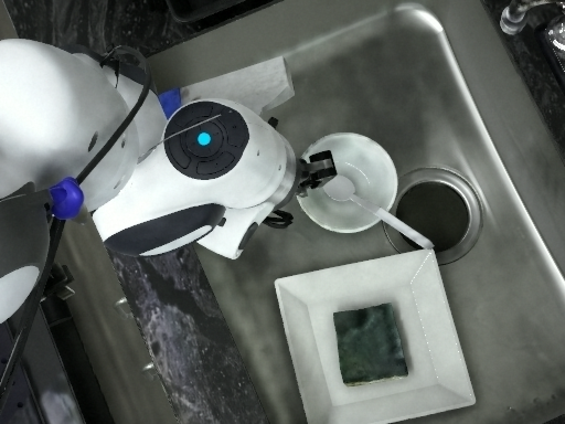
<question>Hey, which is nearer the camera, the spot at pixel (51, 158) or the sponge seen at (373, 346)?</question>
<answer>The spot at pixel (51, 158) is nearer.</answer>
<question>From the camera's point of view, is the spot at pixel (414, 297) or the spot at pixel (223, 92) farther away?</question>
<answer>The spot at pixel (414, 297), by depth.</answer>
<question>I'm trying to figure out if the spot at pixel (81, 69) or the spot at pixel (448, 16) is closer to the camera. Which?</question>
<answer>The spot at pixel (81, 69) is closer.</answer>
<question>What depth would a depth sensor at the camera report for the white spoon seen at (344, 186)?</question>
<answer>It's about 1.51 m away.</answer>
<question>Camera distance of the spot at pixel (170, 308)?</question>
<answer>Roughly 1.34 m from the viewpoint.</answer>
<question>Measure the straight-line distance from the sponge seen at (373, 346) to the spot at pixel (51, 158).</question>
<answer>It comes to 0.70 m.</answer>
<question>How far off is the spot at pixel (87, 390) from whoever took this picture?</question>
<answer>About 2.18 m.</answer>
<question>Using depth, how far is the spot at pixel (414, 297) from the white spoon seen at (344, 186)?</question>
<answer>They're about 0.15 m apart.</answer>
